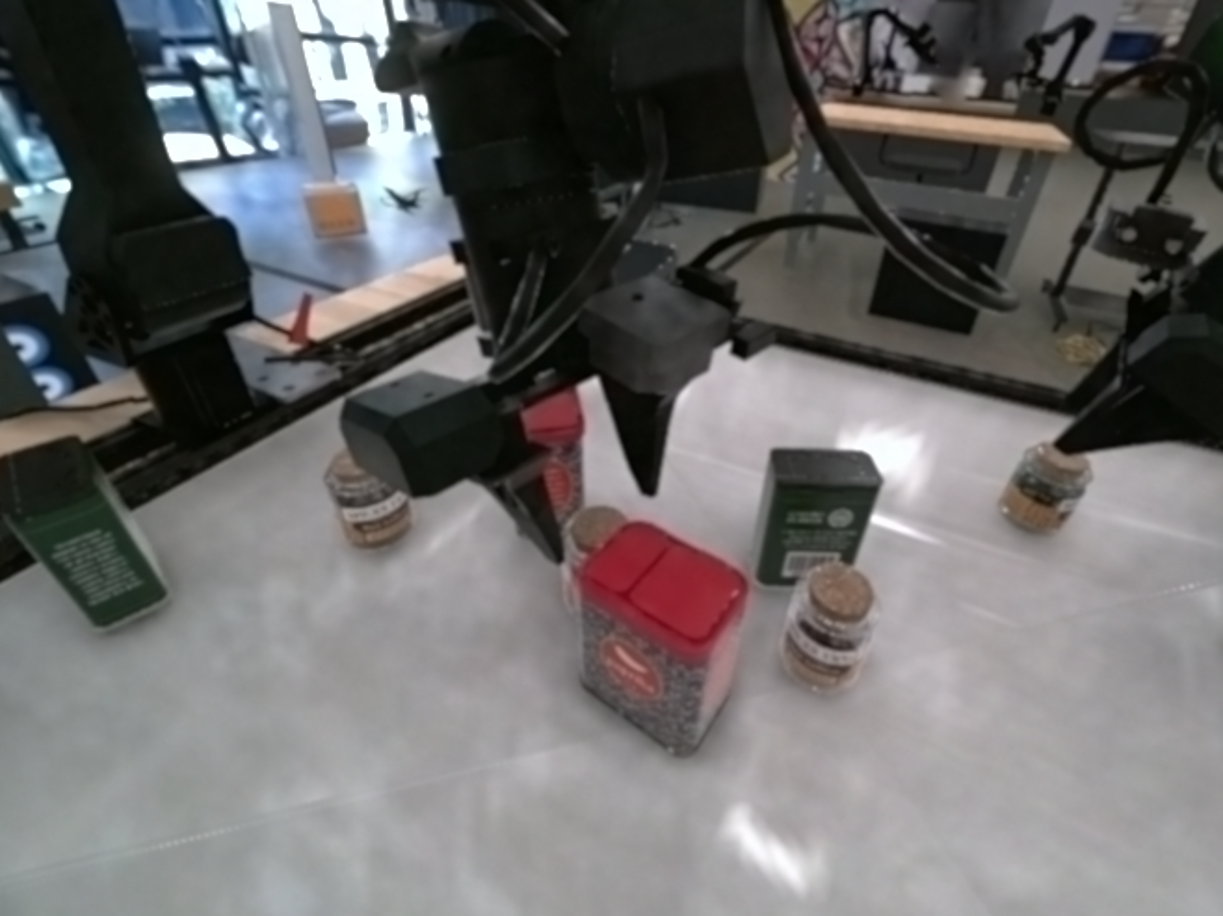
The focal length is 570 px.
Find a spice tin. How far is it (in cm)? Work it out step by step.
Pixel: (105, 586)
Opposite edges: (23, 447), (135, 618)
Apparent span = sqrt((135 - 23)**2 + (618 - 447)**2) = 204 px
Actual span ~ 9.9 cm
Depth = focal length * actual span / apparent span = 570 * 9.9 / 204 = 27.7 cm
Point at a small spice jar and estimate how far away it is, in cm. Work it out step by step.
Pixel: (833, 608)
Opposite edges: (809, 689), (850, 566)
Apparent span = sqrt((850 - 809)**2 + (689 - 566)**2) = 130 px
Actual span ~ 6.4 cm
Depth = focal length * actual span / apparent span = 570 * 6.4 / 130 = 28.1 cm
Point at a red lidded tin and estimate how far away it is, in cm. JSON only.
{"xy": [677, 680], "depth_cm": 22.5}
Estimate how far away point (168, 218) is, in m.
0.332
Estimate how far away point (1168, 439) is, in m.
0.286
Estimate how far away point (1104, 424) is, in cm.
30.5
